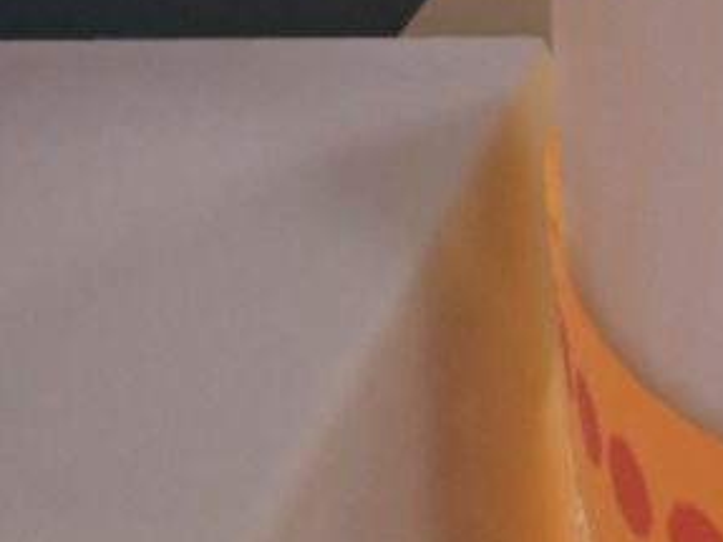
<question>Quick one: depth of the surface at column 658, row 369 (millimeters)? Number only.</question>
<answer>139</answer>
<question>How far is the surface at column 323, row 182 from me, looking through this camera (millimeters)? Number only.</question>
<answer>184</answer>
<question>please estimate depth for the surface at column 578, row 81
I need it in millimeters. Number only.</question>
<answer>147</answer>
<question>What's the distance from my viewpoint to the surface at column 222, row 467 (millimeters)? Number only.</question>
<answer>139</answer>
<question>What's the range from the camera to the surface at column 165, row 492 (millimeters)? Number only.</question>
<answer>137</answer>
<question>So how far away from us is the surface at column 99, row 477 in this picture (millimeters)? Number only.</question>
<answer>140</answer>
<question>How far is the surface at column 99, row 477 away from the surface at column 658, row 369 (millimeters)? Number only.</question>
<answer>48</answer>
